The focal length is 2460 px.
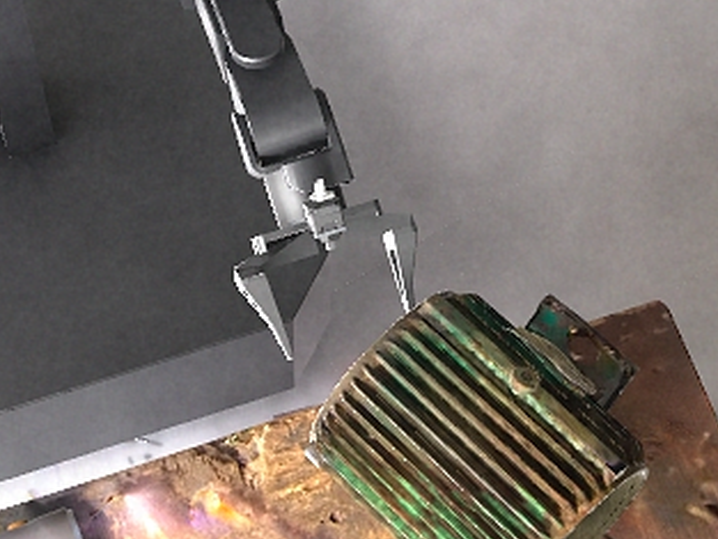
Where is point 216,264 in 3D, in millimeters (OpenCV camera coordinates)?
(-144, -5, 2484)

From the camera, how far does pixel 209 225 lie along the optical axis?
2500mm

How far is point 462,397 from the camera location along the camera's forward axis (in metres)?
1.871

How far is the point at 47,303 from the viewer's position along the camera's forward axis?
246.6 cm

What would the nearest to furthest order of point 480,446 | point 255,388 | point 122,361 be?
1. point 480,446
2. point 122,361
3. point 255,388

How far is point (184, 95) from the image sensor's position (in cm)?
255.4

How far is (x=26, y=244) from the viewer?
2.489 meters

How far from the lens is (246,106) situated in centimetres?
194.2

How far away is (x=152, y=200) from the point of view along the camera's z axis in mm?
2509

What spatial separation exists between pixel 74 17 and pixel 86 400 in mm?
414

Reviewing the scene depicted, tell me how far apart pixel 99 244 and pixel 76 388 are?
15.5cm

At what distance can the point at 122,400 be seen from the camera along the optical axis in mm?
2508

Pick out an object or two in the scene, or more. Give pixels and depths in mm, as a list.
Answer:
- ribbed motor housing (510, 524): 1841 mm

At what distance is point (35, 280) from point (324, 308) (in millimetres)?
324

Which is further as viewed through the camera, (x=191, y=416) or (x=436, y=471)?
(x=191, y=416)

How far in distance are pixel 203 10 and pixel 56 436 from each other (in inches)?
26.00

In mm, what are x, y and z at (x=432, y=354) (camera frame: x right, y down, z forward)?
(56, 65, 1875)

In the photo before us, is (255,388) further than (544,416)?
Yes
